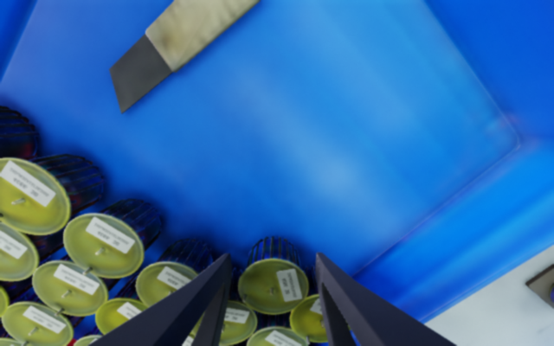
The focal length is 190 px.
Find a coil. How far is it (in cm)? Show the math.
Location: (267, 263)
Opposite edges: (238, 287), (300, 266)
Apparent span = sqrt((300 - 238)^2 + (287 - 266)^2) = 65 px
Actual span: about 3.3 cm
Depth = focal length * actual span / apparent span = 190 * 3.3 / 65 = 9.6 cm
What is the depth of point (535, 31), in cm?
6.6
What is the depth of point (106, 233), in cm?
8.8
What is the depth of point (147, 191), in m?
0.110
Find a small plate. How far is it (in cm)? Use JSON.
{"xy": [542, 286], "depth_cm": 13.4}
